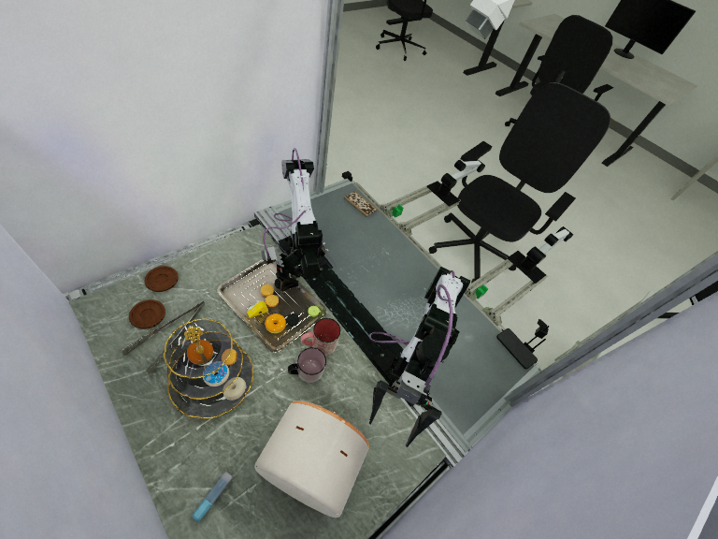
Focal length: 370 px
From the brown wooden coaster near (150,310) to the silver tray near (247,290) it is 32 cm.
From the spot at (309,437) to the purple mug near (314,358) it is 37 cm.
From the spot at (270,206) to the spot at (150,424) it is 95 cm.
From the spot at (481,223) to the spot at (110,65) it is 191 cm.
From the spot at (438,535) to the spot at (321,521) it is 45 cm.
Between the spot at (150,424) and the brown wooden coaster near (150,310), the one closer to the camera is the spot at (150,424).
Relative to the camera, the spot at (270,206) sits at a depth of 163 cm.
